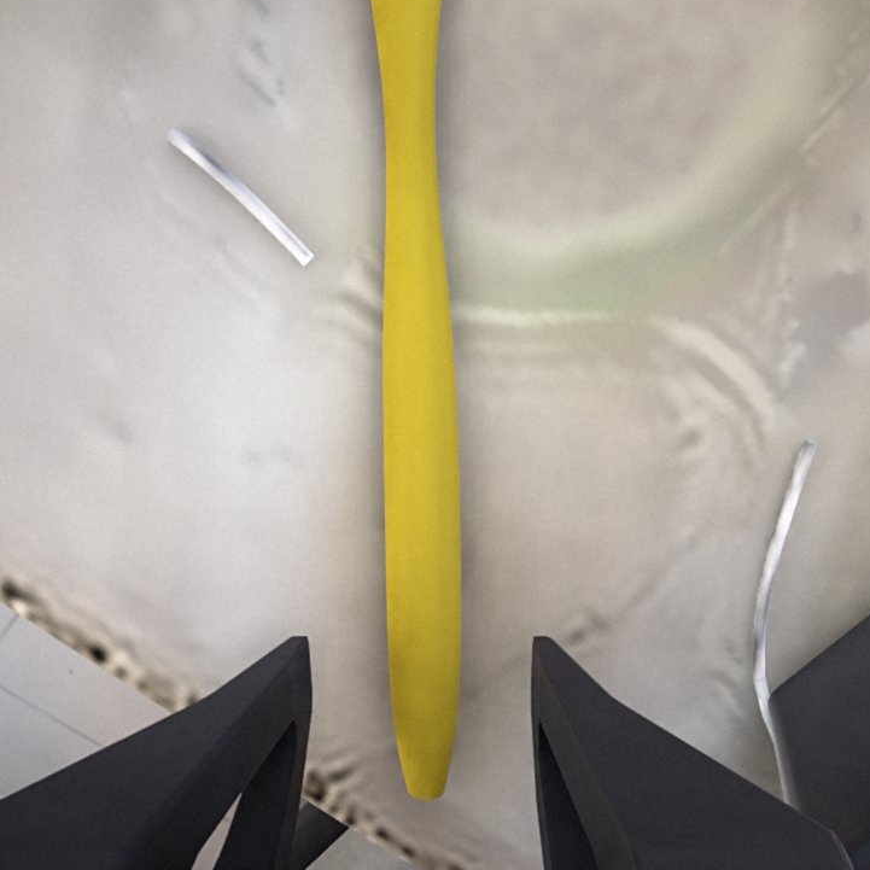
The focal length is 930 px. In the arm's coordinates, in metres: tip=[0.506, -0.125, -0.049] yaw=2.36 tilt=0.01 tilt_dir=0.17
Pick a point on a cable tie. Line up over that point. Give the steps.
Cable tie: pixel (783, 513)
Where the gripper would land: (423, 642)
Error right in the image ≈ 0.061 m
Error up in the image ≈ 0.025 m
Image right, in the arm's axes = (cos(yaw), sin(yaw)) = (cos(2.36), sin(2.36)) = (-0.710, 0.704)
Image up, in the arm's axes = (-sin(yaw), cos(yaw)) = (-0.704, -0.710)
Move = error right × image right + error up × image up = 0.061 × (-0.710, 0.704) + 0.025 × (-0.704, -0.710) = (-0.061, 0.025) m
New position = tip + move = (0.506, -0.125) + (-0.061, 0.025) = (0.445, -0.100) m
Length of the move = √((-0.061)² + 0.025²) = 0.066 m
Lined up already (within 0.02 m)? 0.066 ≥ 0.02, so no
